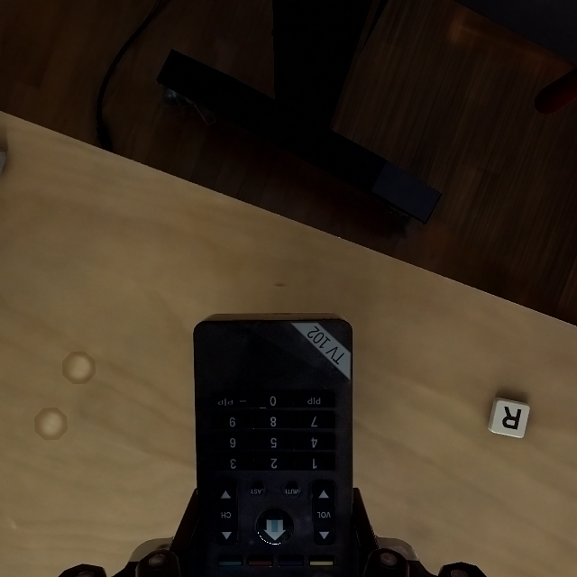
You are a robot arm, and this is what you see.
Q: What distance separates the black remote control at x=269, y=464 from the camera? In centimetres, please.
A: The black remote control at x=269, y=464 appears at a camera distance of 13.7 centimetres.
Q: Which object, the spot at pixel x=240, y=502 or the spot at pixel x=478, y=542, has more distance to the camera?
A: Checking the spot at pixel x=240, y=502 against the spot at pixel x=478, y=542, the farther from the camera turns out to be the spot at pixel x=478, y=542.
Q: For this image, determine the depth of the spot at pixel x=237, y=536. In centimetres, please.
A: The camera sees the spot at pixel x=237, y=536 at a depth of 13.9 centimetres.
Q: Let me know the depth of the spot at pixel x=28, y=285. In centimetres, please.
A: The spot at pixel x=28, y=285 lies at roughly 21.5 centimetres from the camera.
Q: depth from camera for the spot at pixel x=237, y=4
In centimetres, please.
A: The z-distance from the camera to the spot at pixel x=237, y=4 is 94.1 centimetres.
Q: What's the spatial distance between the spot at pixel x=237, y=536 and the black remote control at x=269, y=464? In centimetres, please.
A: The real-world distance between the spot at pixel x=237, y=536 and the black remote control at x=269, y=464 is approximately 2.8 centimetres.
